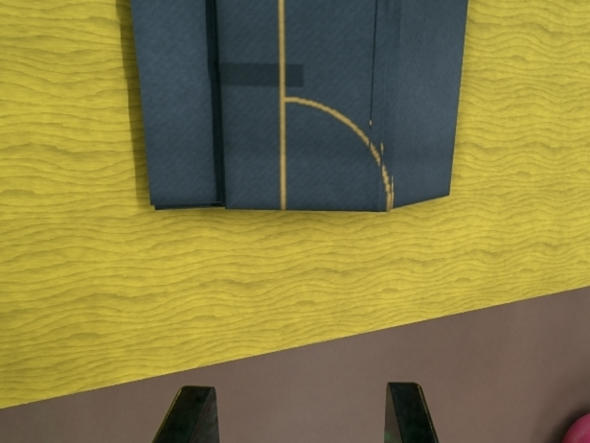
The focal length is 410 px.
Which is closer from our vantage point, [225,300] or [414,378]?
[225,300]

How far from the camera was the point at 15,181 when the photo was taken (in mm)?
209

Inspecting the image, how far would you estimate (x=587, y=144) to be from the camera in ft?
1.038

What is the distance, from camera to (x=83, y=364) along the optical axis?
237 mm

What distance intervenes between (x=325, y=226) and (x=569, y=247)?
0.746 feet

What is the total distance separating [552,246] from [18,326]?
375 mm

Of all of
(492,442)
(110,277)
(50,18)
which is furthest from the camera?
(492,442)

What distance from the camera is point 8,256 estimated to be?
0.705ft

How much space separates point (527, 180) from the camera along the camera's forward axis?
30.6cm

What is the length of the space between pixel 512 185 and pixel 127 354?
0.945 feet

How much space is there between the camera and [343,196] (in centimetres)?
21.0

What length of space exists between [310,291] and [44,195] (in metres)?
0.157

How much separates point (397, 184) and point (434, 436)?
15.8cm

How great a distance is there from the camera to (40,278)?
221 mm

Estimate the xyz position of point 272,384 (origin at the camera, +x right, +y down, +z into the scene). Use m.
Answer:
(-0.021, 0.152, 0.382)

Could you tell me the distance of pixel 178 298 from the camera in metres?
0.245

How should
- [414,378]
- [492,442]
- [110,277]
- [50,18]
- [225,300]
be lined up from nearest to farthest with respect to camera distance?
[50,18], [110,277], [225,300], [414,378], [492,442]

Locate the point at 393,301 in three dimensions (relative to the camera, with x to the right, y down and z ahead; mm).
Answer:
(71, 58, 292)

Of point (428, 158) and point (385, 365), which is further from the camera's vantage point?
point (385, 365)

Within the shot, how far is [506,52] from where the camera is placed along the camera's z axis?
276mm

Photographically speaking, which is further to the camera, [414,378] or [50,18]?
[414,378]

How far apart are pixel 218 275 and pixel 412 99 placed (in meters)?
0.148

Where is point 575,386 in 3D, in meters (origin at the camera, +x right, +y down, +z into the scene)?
(0.380, 0.224, 0.525)
